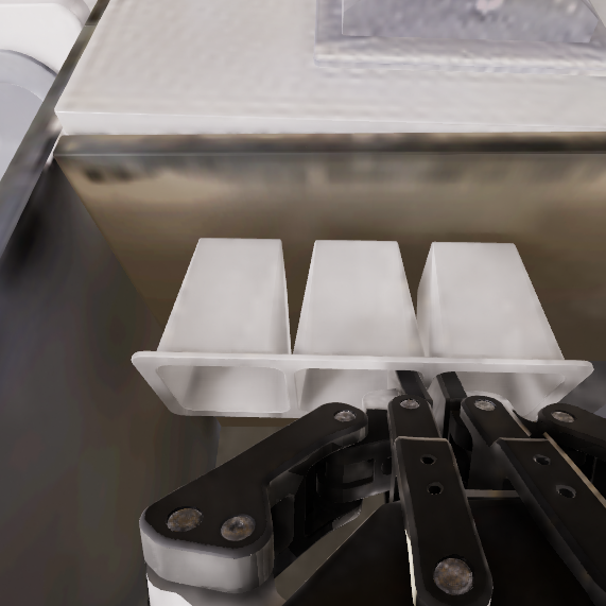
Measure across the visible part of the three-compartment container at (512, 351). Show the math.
True size ≈ 12.1 cm
Opposite edges: (165, 326), (552, 333)
Apparent size = √((552 − 165)² + (333 − 326)²) = 387 px
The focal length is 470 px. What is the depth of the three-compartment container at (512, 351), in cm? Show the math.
Depth = focal length × true size ÷ apparent size = 470 × 12.1 ÷ 387 = 14.7 cm
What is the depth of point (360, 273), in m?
0.16
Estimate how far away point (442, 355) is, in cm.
14.4
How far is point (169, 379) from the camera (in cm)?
15.7
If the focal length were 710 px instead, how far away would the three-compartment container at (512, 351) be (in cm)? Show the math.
Depth = focal length × true size ÷ apparent size = 710 × 12.1 ÷ 387 = 22.2 cm
